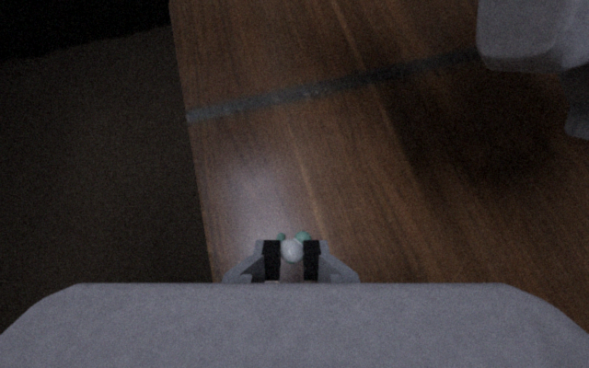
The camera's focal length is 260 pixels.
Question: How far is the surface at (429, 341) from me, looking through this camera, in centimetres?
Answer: 8.5cm

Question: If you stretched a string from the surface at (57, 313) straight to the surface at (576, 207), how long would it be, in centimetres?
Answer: 40.2cm

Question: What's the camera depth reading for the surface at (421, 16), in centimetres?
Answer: 34.6cm

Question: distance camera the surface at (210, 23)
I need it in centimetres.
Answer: 34.6cm

